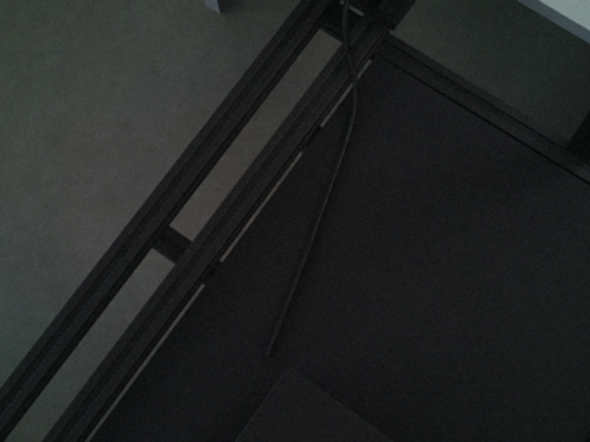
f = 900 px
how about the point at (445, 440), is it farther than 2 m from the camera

No.

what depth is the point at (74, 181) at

Close to 1.791 m.

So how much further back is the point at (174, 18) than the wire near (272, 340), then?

About 0.901 m.

